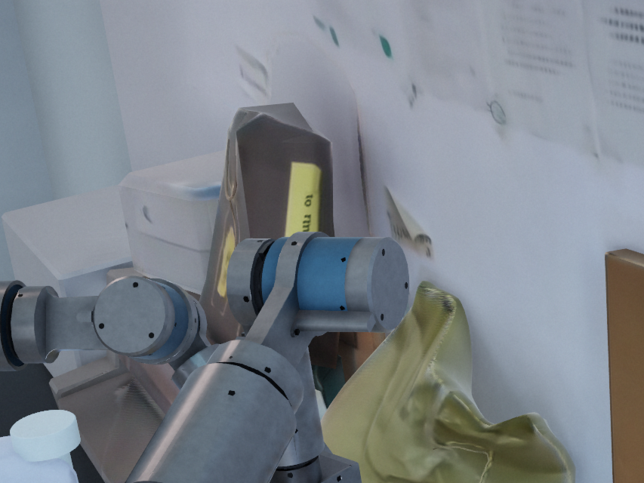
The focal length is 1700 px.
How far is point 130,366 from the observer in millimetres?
2394

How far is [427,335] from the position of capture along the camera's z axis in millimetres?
1913

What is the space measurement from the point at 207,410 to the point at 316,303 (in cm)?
12.4

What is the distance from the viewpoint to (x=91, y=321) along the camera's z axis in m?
1.27

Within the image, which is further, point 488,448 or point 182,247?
point 182,247

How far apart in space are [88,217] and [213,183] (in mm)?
534

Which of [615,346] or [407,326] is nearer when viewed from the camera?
[615,346]

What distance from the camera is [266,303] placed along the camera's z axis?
1.04m

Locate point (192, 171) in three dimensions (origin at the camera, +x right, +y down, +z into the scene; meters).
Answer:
(-0.181, -0.097, 2.367)

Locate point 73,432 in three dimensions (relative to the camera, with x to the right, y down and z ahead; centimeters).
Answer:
(-29.7, 22.9, 202.9)

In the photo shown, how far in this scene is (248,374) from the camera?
977 millimetres

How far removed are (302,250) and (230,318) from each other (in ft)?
3.49

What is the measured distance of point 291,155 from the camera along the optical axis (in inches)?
79.09

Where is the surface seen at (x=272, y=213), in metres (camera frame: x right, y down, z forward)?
(-0.059, -0.033, 2.026)

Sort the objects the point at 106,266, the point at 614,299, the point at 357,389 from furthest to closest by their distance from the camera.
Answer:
the point at 106,266 > the point at 357,389 > the point at 614,299

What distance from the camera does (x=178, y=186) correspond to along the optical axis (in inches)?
90.38

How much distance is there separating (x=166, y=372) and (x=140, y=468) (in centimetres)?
128.3

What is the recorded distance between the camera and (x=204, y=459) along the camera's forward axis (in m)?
0.93

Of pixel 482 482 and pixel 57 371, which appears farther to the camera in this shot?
pixel 57 371

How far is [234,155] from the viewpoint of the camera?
6.924 ft

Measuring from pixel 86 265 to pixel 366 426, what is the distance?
31.60 inches

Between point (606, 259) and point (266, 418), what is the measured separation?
0.67 meters

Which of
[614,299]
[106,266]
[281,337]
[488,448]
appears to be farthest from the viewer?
[106,266]
